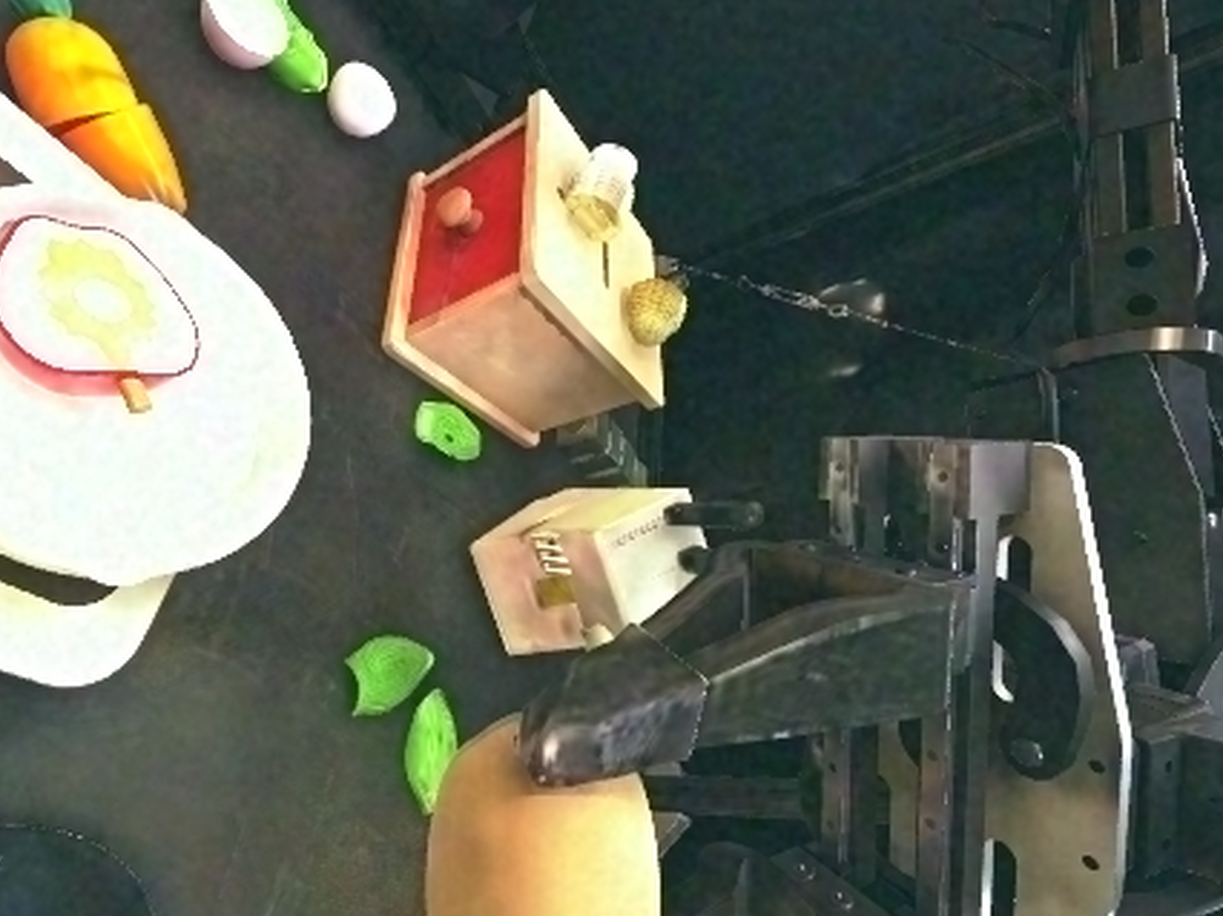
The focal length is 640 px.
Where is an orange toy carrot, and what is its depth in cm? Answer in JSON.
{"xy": [64, 67], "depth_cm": 22.6}
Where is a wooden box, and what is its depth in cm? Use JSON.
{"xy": [500, 216], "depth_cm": 36.9}
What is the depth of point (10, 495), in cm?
17.6
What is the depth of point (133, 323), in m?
0.191
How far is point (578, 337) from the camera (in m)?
0.357
